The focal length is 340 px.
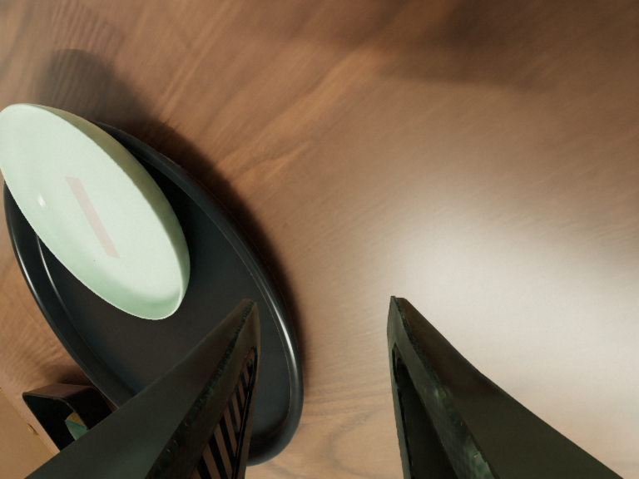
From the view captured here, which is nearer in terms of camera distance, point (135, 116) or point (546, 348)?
point (546, 348)

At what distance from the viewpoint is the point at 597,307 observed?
0.16 m

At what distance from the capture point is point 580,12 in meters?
0.13

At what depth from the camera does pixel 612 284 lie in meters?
0.16

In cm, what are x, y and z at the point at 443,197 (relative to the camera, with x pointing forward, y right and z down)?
(17.4, 6.4, -2.2)

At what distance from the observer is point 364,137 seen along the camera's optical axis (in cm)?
18.0

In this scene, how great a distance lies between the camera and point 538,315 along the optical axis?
177 millimetres

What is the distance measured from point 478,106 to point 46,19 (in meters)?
0.30

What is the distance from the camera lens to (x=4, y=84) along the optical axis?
302mm

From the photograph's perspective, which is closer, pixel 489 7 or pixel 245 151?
pixel 489 7

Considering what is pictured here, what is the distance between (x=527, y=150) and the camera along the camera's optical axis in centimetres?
15.0

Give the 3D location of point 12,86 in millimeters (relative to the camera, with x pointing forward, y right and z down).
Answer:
(298, -269, -135)

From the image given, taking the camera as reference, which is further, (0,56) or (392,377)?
(0,56)

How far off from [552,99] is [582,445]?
0.630 ft

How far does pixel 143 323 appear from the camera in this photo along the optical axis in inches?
13.95

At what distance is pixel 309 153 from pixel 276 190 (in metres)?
0.04

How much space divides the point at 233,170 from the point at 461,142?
0.464 ft

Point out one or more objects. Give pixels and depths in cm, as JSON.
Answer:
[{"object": "pale green plate", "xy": [132, 224], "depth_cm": 26.6}]
